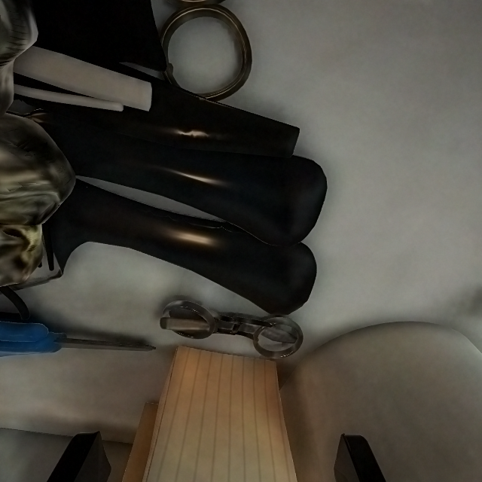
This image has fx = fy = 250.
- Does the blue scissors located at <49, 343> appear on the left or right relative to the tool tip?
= left
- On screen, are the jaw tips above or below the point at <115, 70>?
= below
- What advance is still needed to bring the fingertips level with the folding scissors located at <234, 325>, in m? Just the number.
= 0.046
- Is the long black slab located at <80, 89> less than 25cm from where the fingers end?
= yes
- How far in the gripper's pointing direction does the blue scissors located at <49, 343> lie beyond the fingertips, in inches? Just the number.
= 1.5
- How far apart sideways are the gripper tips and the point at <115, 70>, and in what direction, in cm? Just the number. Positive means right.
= -2.9
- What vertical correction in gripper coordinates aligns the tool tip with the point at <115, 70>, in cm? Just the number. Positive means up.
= 11.1
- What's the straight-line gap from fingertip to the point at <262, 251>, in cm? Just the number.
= 6.4
